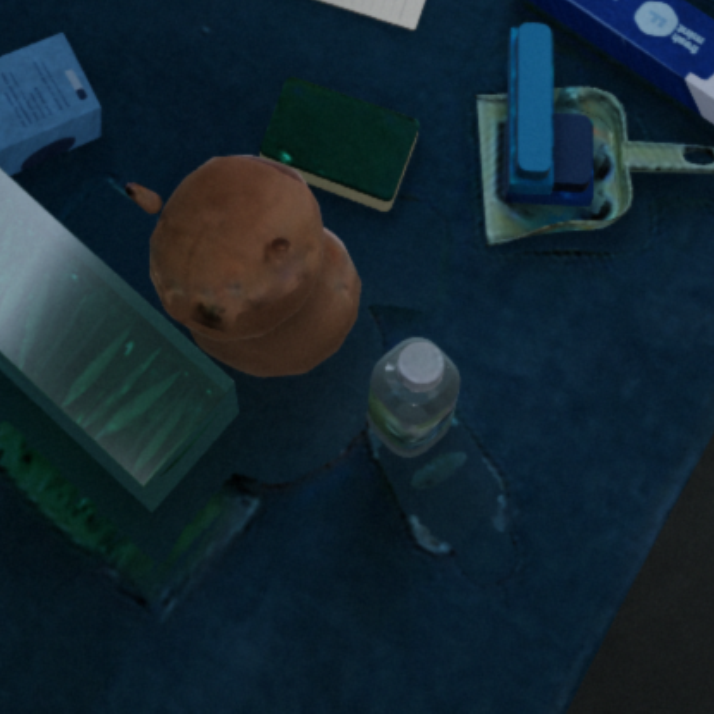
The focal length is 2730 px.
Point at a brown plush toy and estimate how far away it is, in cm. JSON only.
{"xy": [264, 312], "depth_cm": 196.4}
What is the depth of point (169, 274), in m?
1.962
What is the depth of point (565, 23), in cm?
221.5
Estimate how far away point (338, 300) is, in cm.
202.0
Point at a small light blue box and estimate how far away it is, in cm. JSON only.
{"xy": [14, 129], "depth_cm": 207.1}
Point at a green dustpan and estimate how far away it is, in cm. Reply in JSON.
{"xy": [492, 110], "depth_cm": 217.9}
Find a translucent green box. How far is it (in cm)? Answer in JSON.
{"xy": [83, 346], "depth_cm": 197.3}
